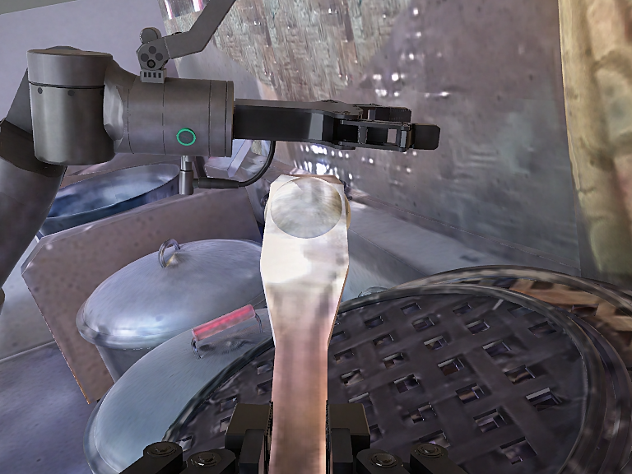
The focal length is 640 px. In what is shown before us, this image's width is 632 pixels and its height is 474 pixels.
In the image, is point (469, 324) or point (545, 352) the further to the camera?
point (469, 324)

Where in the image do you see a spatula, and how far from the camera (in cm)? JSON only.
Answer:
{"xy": [309, 260], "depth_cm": 22.1}

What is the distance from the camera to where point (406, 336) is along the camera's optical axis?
585mm

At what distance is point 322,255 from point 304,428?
83 millimetres

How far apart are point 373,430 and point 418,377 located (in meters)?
0.060

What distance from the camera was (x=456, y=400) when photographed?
47.4 cm

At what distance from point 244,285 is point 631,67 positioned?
0.877m

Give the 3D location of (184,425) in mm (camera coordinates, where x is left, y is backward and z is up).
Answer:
(121, -587, -174)

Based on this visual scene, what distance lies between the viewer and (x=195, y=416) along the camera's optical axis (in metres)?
0.595

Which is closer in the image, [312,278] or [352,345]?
[312,278]

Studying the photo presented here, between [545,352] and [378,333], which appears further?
[378,333]

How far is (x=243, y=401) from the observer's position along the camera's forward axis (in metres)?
0.588

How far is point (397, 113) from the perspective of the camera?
1.749 feet

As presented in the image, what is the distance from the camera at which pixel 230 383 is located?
2.066ft

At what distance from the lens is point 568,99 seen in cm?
71.5

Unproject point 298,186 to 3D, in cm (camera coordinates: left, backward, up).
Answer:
(0.8, -27.2, 2.2)

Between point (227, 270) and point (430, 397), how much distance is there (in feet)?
2.979

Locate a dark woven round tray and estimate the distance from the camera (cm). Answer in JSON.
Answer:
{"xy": [559, 446], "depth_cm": 39.3}

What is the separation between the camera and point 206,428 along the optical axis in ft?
1.861
